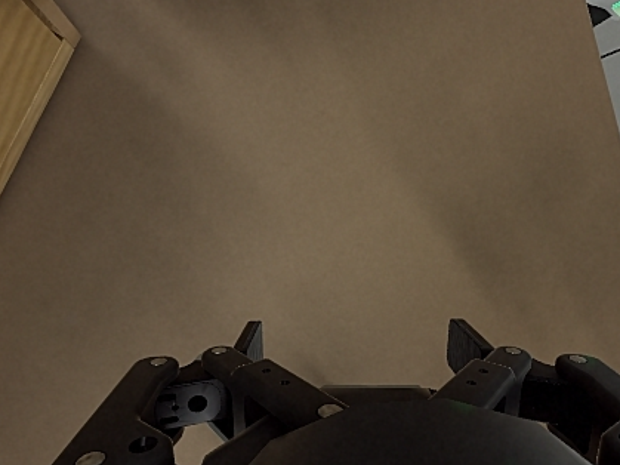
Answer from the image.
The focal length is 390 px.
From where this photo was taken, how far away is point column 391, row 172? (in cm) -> 40.7
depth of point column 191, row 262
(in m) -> 0.368
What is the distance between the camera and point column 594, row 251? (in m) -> 0.475
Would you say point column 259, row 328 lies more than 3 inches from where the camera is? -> Yes
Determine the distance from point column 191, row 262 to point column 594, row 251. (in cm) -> 47.6
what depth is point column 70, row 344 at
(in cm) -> 34.9
